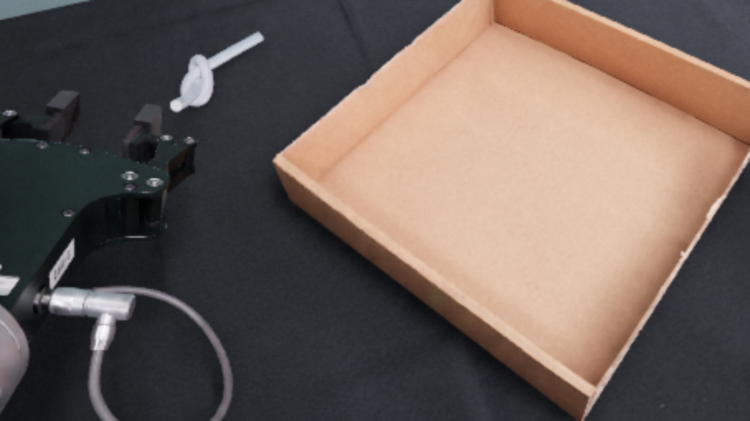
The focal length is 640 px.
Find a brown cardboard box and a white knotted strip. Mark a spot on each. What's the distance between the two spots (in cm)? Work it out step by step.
Brown cardboard box: pixel (550, 169), depth ~ 37.7 cm
White knotted strip: pixel (192, 96), depth ~ 39.8 cm
Difference in the image plane ~ 22.6 cm
Depth difference = 39.8 - 37.7 = 2.1 cm
Total distance = sqrt(difference in the image plane**2 + depth difference**2) = sqrt(22.6**2 + 2.1**2) = 22.7 cm
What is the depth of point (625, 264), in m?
0.337
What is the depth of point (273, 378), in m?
0.308
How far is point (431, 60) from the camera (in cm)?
41.9
